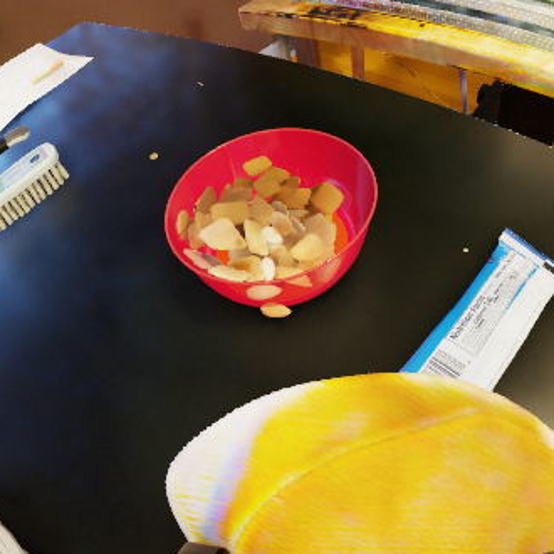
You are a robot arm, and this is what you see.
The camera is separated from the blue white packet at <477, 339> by 8.3 inches.
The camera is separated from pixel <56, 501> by 8.6 inches.
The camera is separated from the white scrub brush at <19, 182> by 13.6 inches.
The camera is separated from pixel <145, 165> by 14.4 inches.
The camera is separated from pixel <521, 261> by 9.3 inches.
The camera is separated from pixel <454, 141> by 12.6 inches.
